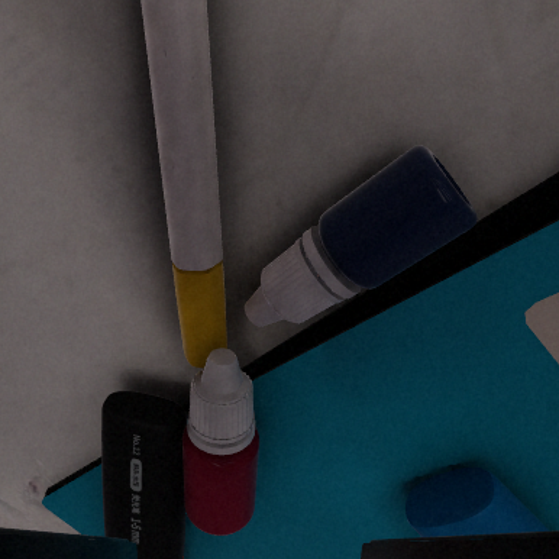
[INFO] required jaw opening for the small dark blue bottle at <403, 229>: 20 mm
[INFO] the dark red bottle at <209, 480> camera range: 145 mm
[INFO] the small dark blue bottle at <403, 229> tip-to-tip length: 35 mm
